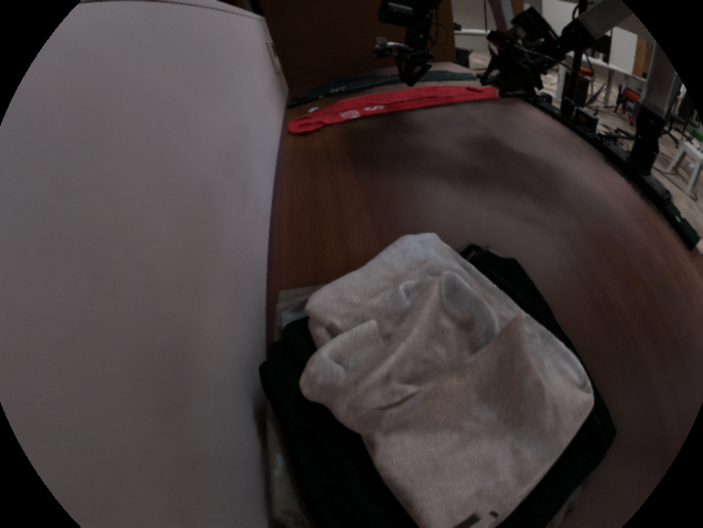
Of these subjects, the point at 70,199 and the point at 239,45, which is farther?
the point at 239,45

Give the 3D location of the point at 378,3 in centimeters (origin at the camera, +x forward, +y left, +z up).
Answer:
(70.5, -11.5, 110.6)

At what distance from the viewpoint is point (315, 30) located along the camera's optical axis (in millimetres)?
786

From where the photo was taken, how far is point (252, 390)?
8.31 inches

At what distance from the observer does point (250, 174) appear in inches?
13.84

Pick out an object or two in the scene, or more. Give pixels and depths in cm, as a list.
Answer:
- white folded clothes (429, 415): 13.6 cm
- red clothes (383, 104): 59.9 cm
- dark green t-shirt (352, 87): 78.4 cm

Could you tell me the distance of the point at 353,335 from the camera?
0.170 m

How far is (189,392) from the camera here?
13.2 cm

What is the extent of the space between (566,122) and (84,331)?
0.870 m

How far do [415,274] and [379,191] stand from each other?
0.216m

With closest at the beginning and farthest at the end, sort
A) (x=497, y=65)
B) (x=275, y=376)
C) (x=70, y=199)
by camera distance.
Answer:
(x=70, y=199) → (x=275, y=376) → (x=497, y=65)

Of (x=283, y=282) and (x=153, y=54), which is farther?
(x=283, y=282)

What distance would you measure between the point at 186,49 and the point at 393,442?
0.415 meters

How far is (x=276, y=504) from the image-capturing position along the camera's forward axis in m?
0.132

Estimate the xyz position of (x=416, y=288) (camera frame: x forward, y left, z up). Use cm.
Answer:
(20.2, -5.1, -1.9)

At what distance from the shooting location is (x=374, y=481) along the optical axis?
5.16 inches

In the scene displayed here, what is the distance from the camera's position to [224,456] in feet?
0.444

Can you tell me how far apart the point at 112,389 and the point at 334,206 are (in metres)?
0.357
